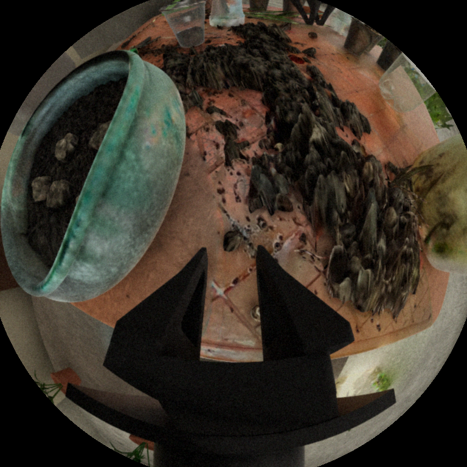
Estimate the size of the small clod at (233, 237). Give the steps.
Physical size ≈ 1.8 cm
Endpoints: (233, 229), (233, 250)
Size in the image = 250 − 229 = 21 px
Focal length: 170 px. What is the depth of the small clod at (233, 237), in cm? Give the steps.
Distance = focal length × physical size / size in the image = 170 × 1.8 / 21 = 14.6 cm
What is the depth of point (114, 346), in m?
0.035
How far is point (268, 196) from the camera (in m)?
0.138
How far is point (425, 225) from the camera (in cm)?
12.0
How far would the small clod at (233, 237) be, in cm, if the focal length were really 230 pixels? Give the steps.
Distance = focal length × physical size / size in the image = 230 × 1.8 / 21 = 19.7 cm
